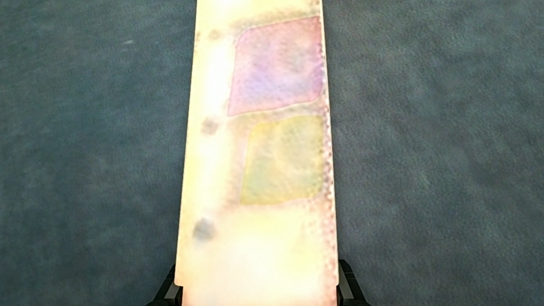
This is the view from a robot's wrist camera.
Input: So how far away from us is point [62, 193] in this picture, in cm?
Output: 16.6 cm
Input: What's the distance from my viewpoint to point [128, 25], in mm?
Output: 192 mm
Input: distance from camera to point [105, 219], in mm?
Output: 162 mm
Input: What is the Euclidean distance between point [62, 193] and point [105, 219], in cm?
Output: 3.8 cm
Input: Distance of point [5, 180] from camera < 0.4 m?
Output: yes
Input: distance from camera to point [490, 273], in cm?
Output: 15.5 cm
